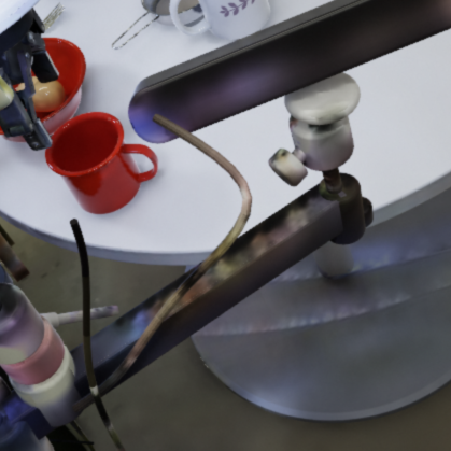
The z-distance from the camera to the red mug near (x=82, y=145) is 111.5 centimetres.
Width-wise, the red mug near (x=82, y=145) comes in at 11.4 centimetres.
